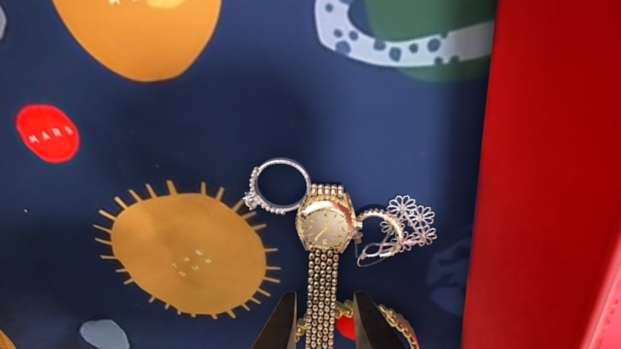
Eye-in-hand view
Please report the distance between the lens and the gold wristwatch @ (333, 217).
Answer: approximately 10.0 centimeters
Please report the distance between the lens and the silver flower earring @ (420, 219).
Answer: approximately 10.7 centimeters
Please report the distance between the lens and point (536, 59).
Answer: approximately 6.6 centimeters
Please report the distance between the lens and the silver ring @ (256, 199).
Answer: approximately 10.3 centimeters
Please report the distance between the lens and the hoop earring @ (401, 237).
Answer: approximately 10.1 centimeters
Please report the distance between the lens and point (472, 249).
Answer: approximately 11.2 centimeters
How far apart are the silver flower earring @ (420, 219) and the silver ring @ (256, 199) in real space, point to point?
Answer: approximately 5.8 centimeters
